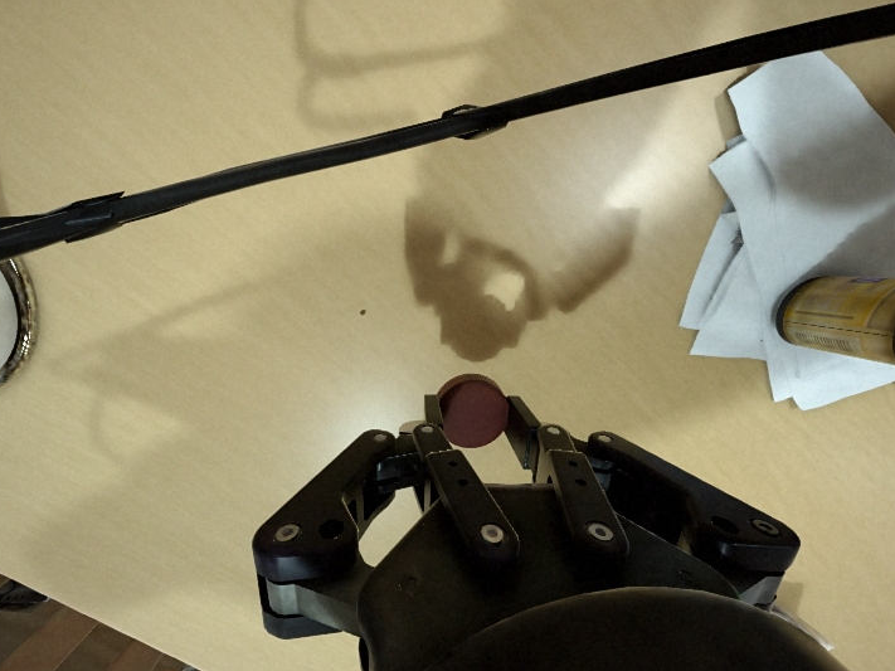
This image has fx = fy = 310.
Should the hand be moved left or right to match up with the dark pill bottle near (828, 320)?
right

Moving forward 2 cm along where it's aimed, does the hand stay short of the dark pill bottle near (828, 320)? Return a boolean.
False

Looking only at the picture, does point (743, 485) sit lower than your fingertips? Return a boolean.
True

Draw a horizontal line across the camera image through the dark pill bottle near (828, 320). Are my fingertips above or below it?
Below

